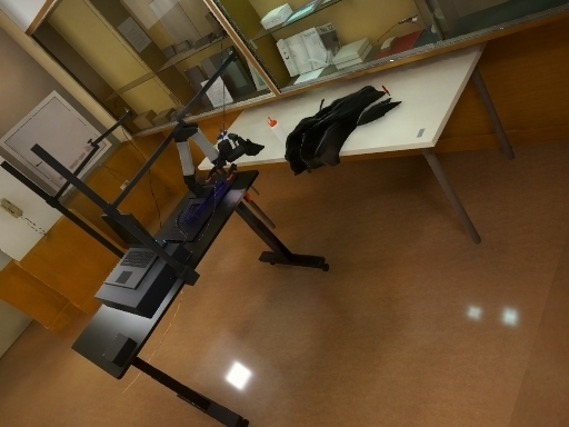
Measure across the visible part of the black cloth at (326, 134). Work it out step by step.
Physical size: about 61.0 cm
Opposite edges: (292, 169), (374, 88)
Size in pixels = sqrt((374 - 292)^2 + (169 - 88)^2) = 115 px
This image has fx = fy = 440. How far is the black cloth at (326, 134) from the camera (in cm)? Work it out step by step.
Depth = focal length * physical size / size in pixels = 440 * 61.0 / 115 = 233.4 cm
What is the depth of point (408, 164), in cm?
300.5
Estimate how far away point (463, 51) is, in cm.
204.6
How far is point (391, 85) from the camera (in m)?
2.244
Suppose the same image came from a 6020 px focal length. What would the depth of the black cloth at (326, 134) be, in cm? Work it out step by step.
Depth = focal length * physical size / size in pixels = 6020 * 61.0 / 115 = 3193.2 cm
